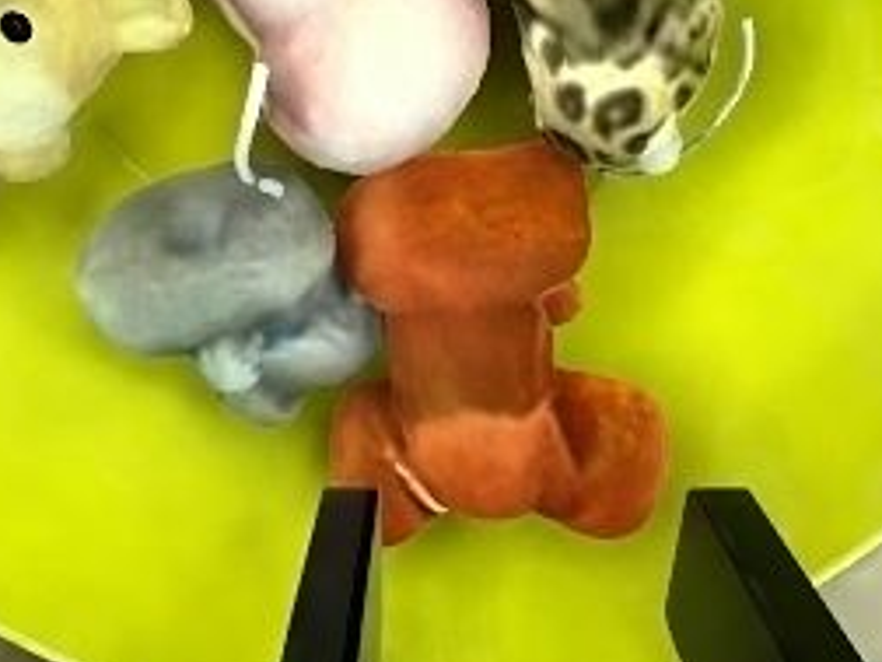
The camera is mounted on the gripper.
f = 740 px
Q: For a 9 centimetres opening, is the grey plush animal at x=246, y=316 narrow enough? (yes/no)
A: Yes.
Q: Estimate the true distance between the grey plush animal at x=246, y=316 and the orange-brown plush animal at x=505, y=429.
A: 4.9 centimetres.
Q: Find the depth of the orange-brown plush animal at x=505, y=429.
A: 13.1 centimetres.
Q: How far away from the viewer does the grey plush animal at x=246, y=316 sit?
A: 12.7 centimetres.
